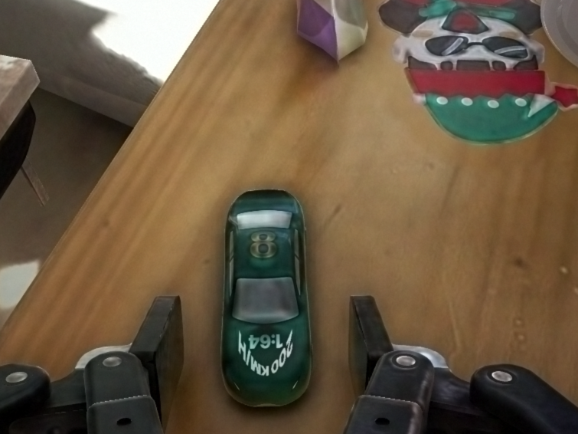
1. Nearest to the fingers out of the dark green toy car @ 268,278 and the drink pouch @ 341,7?
the dark green toy car
2. Going by the picture from the wrist, should the gripper shift up or shift down to point at point 373,97?
up
3. Distance the end effector must still advance to draw even with point 136,241?
about 1.6 inches
4. In its own camera frame, must the tool tip rise or drop to point straight at point 136,241?
up
5. Along the line the hand is pointing, how far ahead of the fingertips does point 373,97 lie?
about 3.7 inches
6. Could you work out how far sideways the hand must move to line up with point 373,97?
right: 1.7 inches
7. What lateral offset separates point 136,241 from the gripper's fingertips?
left: 1.8 inches
